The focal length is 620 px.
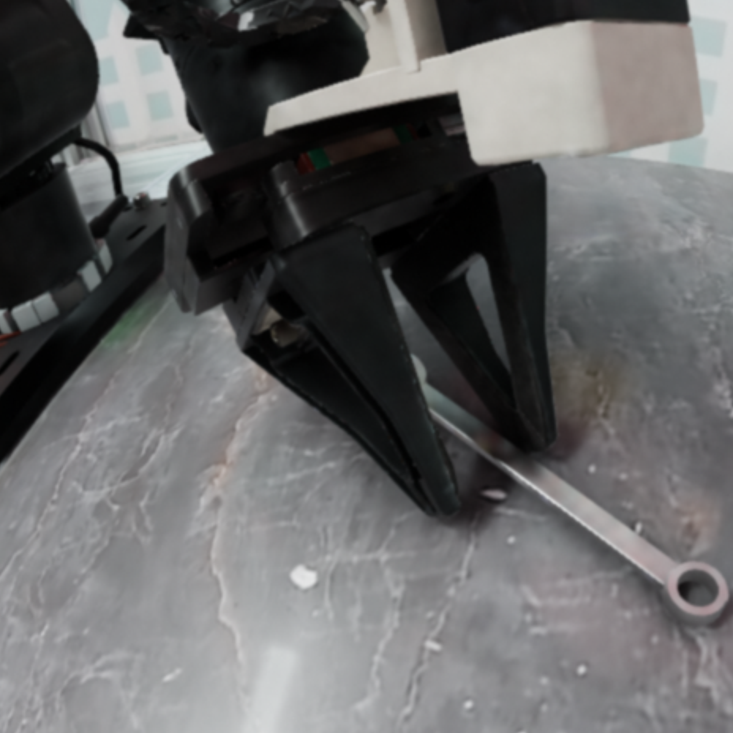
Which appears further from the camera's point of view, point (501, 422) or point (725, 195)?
point (725, 195)

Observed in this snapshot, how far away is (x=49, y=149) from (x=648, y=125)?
277mm

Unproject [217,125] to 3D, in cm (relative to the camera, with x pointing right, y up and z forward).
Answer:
(-4.3, 6.6, 16.1)

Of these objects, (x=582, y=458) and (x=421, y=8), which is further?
(x=582, y=458)

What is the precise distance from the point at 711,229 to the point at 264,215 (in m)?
0.245

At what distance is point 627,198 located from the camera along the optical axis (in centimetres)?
31.7

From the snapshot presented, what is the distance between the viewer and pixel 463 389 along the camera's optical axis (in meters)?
0.210

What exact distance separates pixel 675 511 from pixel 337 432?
4.33 inches

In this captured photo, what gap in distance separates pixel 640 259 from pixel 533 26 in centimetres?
21.2

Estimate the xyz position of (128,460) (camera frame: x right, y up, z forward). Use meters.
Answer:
(-0.088, -0.030, 0.215)

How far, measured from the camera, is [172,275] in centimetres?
16.9

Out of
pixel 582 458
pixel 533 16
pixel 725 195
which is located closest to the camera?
pixel 533 16

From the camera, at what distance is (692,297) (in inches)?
9.27

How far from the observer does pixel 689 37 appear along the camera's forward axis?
0.269 ft

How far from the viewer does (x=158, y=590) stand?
6.63 inches

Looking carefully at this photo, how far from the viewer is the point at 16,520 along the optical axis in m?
0.204

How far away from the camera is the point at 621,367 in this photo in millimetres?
206
